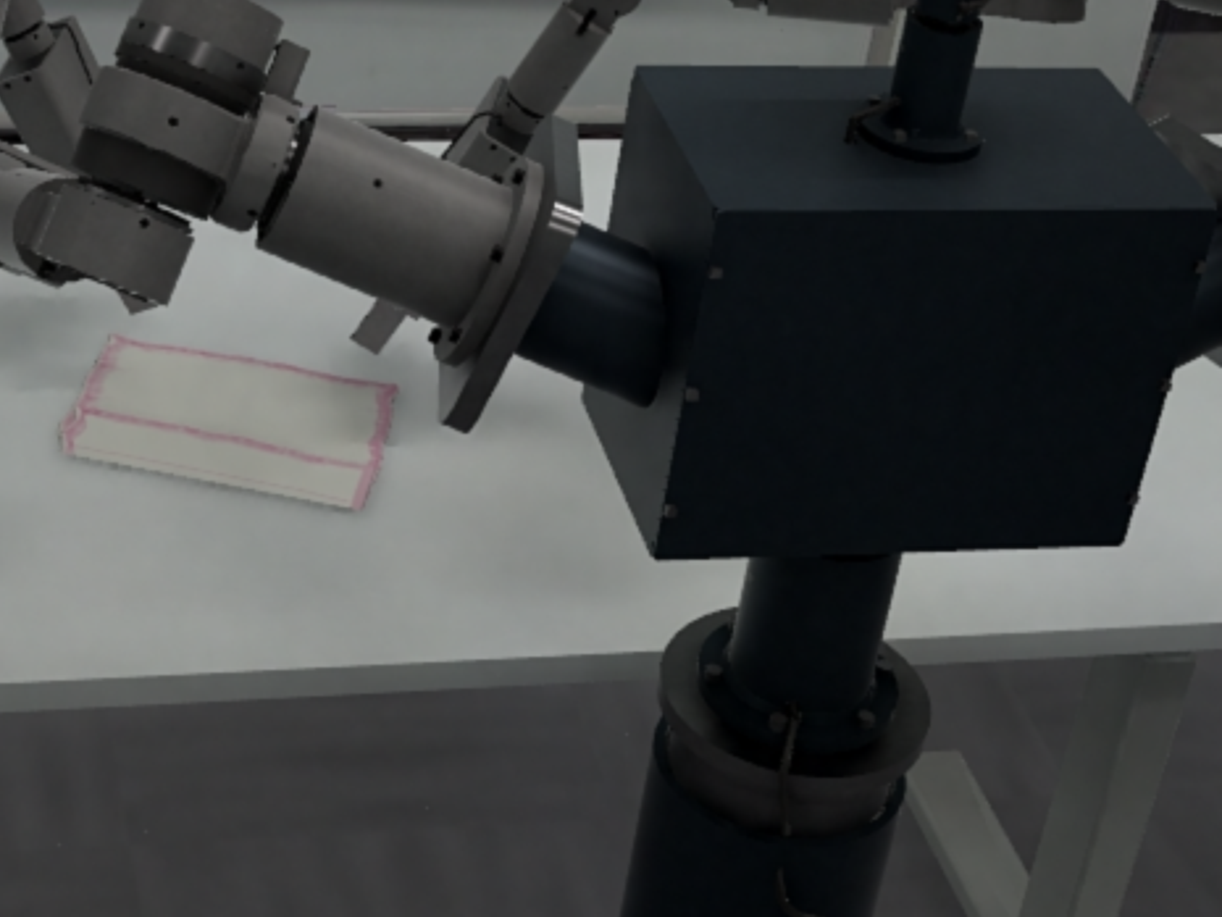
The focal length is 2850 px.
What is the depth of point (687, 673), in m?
1.700
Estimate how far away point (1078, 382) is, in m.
1.510
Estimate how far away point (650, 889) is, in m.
1.738
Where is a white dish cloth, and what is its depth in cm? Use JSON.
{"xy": [180, 413], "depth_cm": 209.5}
